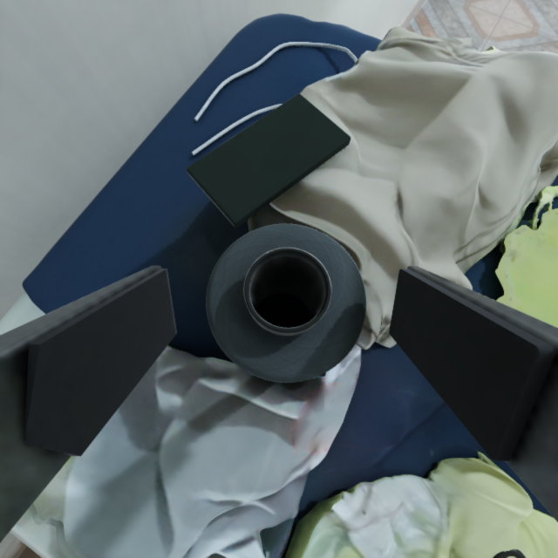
The yellow green fabric strip at pixel (547,193) sits 28.0 cm from the camera.
Point (176,170) sits 29.6 cm from the camera.
The dark grey cylinder at pixel (256,265) sits 9.3 cm from the camera.
